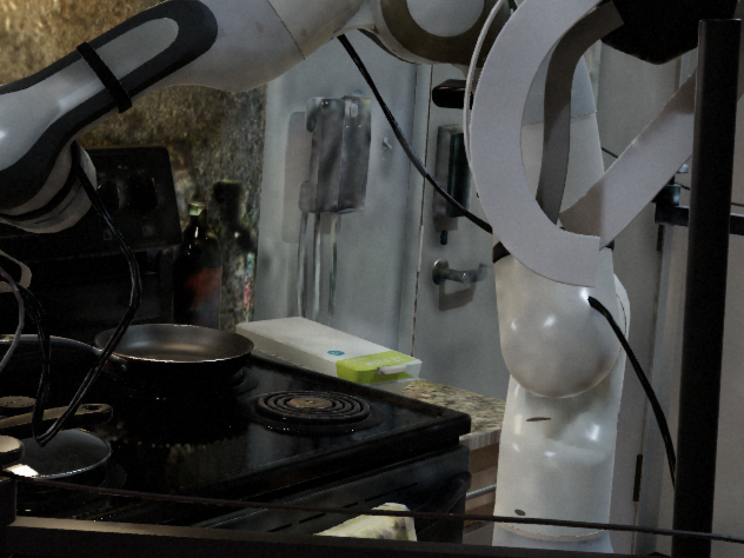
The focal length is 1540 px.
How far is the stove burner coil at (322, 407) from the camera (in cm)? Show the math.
Real span ~ 14.2 cm
Edge pixels: (260, 407), (369, 407)
Span in the image = 369 - 260 = 109 px
Distance = focal length * real span / span in the image = 1540 * 14.2 / 109 = 200.6 cm
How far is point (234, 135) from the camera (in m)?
2.510
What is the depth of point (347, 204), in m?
2.761
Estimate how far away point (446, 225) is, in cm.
305.4
